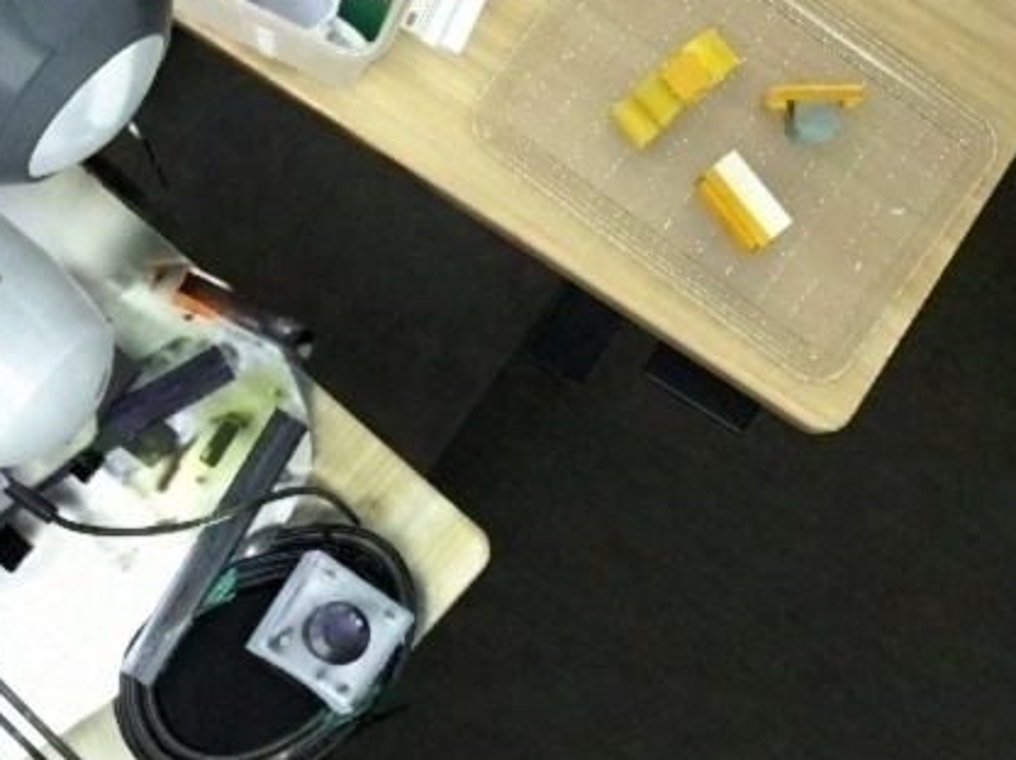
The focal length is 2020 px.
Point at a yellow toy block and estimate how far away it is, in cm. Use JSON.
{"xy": [634, 123], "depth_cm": 140.1}
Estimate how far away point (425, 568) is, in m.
1.40
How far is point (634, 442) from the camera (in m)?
2.21
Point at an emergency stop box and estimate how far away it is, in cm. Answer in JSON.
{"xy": [317, 634], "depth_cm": 125.3}
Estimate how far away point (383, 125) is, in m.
1.41
